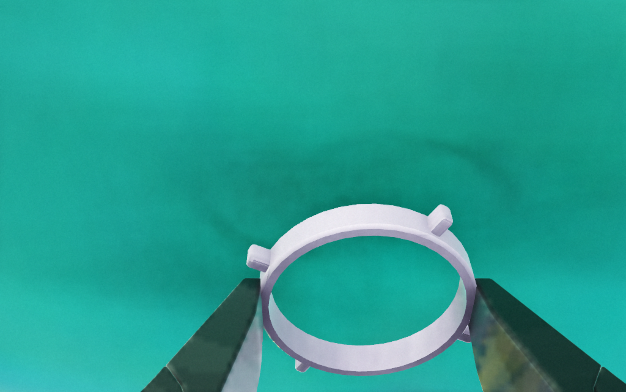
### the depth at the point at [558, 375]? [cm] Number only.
10.3

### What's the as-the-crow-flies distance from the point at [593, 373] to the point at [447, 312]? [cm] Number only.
4.7

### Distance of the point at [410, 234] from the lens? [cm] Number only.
12.5

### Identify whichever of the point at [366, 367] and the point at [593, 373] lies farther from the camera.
point at [366, 367]

